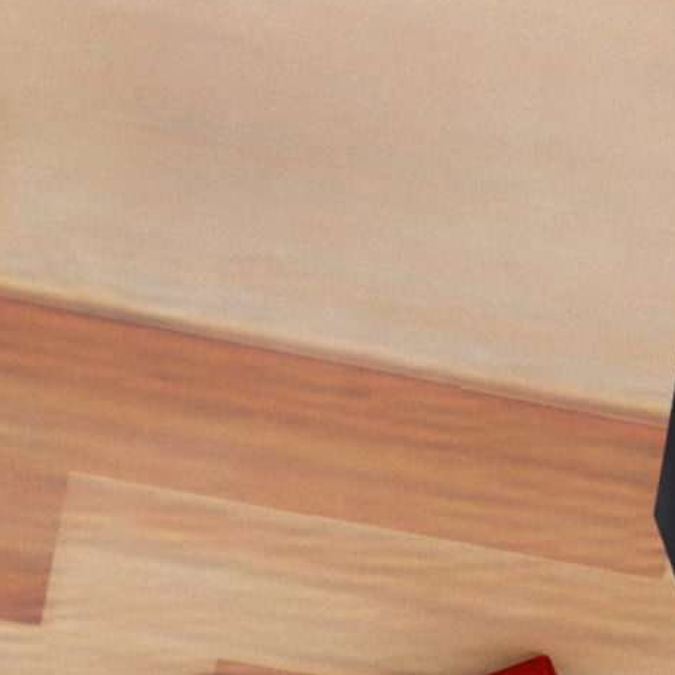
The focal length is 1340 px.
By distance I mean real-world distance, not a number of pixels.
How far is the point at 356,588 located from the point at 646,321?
0.223 ft

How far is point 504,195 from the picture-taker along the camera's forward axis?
0.710 ft

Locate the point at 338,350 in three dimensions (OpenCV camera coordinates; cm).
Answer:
(0.0, 0.2, 22.3)

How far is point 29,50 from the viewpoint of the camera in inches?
7.99

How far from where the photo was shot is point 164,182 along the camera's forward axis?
21.1 centimetres

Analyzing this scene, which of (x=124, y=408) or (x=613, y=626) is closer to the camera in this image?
(x=124, y=408)

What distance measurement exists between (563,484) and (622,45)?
0.075m

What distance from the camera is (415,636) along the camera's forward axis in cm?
24.2

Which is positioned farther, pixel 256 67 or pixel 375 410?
pixel 375 410

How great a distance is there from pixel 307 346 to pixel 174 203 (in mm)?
32

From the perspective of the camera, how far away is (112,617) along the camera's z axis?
0.775 ft

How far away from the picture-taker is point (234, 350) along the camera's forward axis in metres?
0.222

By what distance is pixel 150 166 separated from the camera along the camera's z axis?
210 millimetres

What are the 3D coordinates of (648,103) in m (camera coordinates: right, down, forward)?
(0.049, -0.037, 0.213)

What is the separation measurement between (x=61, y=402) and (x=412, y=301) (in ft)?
0.200

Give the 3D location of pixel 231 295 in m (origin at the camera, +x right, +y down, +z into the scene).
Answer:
(-0.017, -0.007, 0.219)

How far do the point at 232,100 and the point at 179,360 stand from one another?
0.044 metres

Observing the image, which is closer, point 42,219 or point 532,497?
point 42,219

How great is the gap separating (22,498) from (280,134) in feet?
0.251

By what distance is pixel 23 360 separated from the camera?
0.220 m

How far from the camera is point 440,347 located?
0.224m
